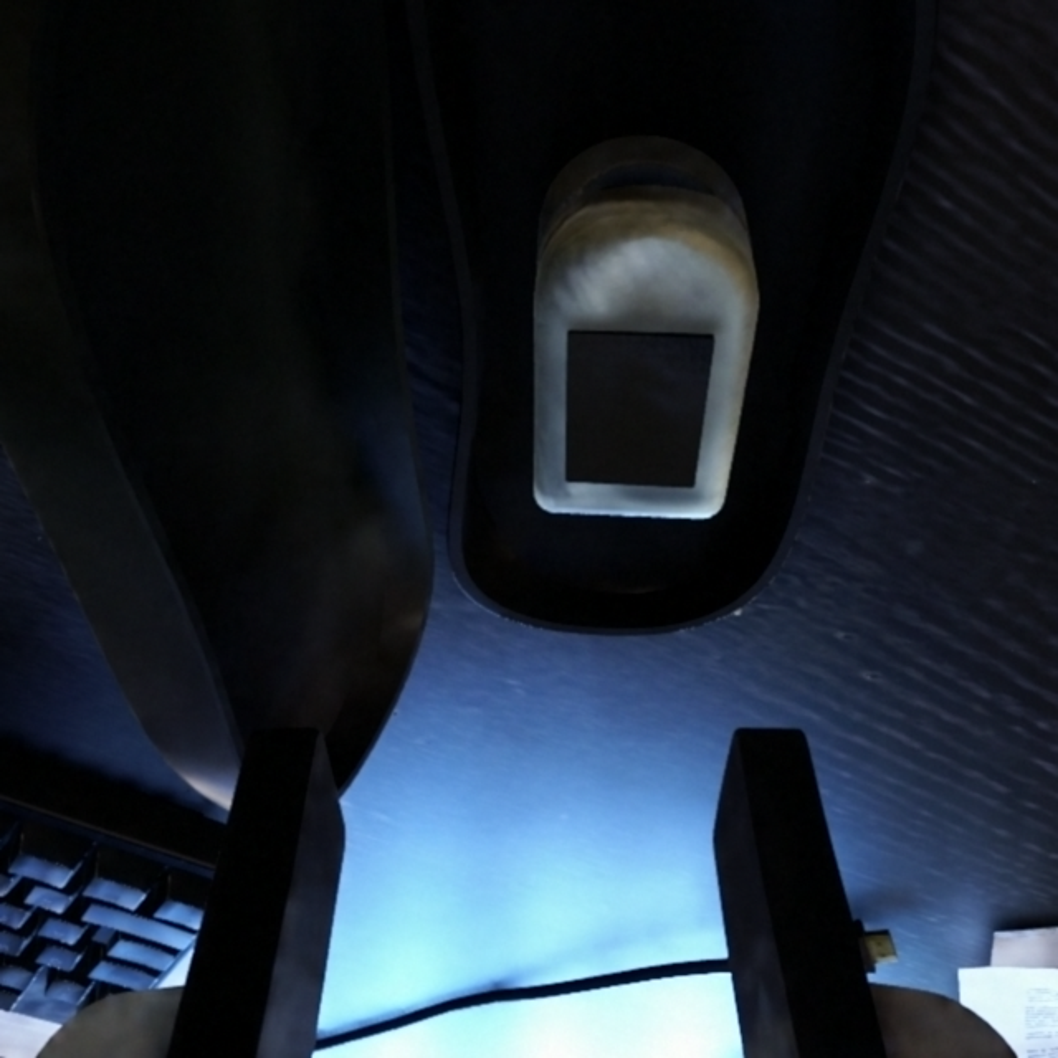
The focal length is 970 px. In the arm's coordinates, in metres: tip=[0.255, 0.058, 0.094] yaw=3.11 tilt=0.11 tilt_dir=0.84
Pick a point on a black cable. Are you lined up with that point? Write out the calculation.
Black cable: pixel (523, 992)
Going straight down, the gripper lands at: (558, 387)
Error right in the picture ≈ -0.008 m
Error up in the picture ≈ -0.349 m
Picture right, in the arm's axes = (cos(yaw), sin(yaw)) = (cos(3.11), sin(3.11)) = (-1.000, 0.032)
Picture up, in the arm's axes = (-sin(yaw), cos(yaw)) = (-0.032, -1.000)
Move = error right * picture right + error up * picture up = -0.008 * (-1.000, 0.032) + (-0.349) * (-0.032, -1.000) = (0.019, 0.349) m
Goal = tip + move = (0.255, 0.058) + (0.019, 0.349) = (0.274, 0.407) m
Distance to move = sqrt(0.019^2 + 0.349^2) = 0.350 m
Lined up (within 0.02 m)? 0.350 >= 0.02, so no
